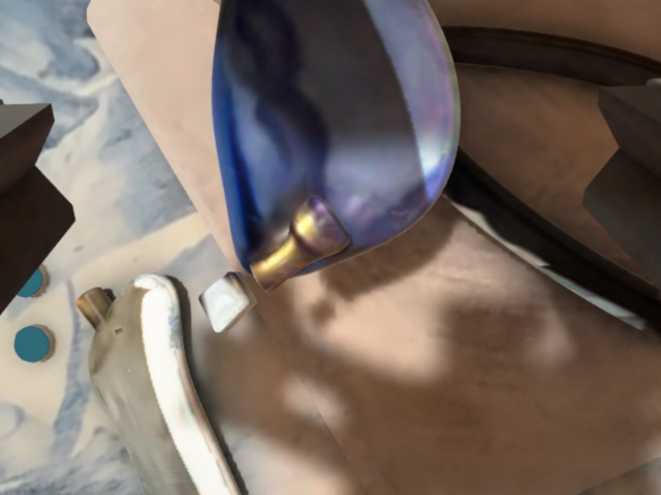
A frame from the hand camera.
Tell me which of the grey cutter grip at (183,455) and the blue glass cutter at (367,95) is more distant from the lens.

grey cutter grip

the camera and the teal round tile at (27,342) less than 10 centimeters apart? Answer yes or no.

no

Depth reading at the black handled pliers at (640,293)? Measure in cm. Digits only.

20.6

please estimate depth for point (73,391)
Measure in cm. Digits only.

25.5

